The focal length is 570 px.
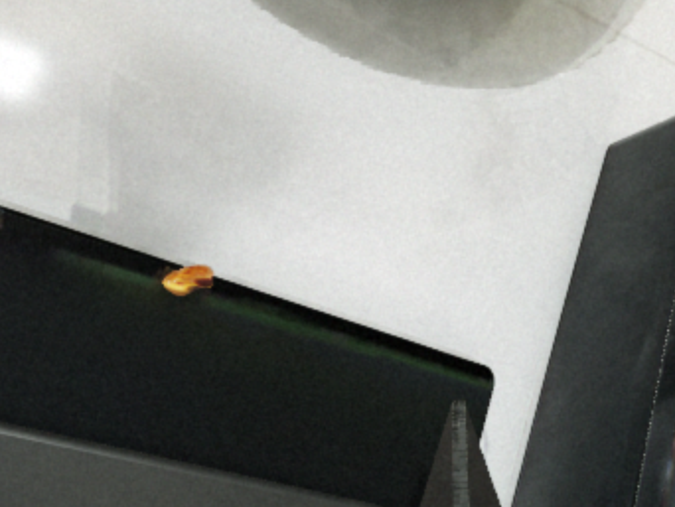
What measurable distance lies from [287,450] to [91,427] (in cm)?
6.2

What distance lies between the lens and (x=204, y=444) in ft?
0.721

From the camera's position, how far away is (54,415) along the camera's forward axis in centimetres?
21.0

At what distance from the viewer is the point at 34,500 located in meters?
0.207

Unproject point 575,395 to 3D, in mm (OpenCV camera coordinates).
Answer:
(133, 74, 310)

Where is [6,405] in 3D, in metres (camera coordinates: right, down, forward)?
(-0.093, 0.040, 0.207)

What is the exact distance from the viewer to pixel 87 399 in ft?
0.696

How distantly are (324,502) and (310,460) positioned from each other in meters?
0.014

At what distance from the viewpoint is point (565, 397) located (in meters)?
0.319

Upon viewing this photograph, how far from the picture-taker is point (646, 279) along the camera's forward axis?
279 millimetres

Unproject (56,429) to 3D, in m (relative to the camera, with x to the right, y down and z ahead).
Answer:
(-0.080, 0.049, 0.210)

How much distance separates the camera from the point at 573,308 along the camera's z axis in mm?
339

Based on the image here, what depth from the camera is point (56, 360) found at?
0.689 ft

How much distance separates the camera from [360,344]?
23.2cm
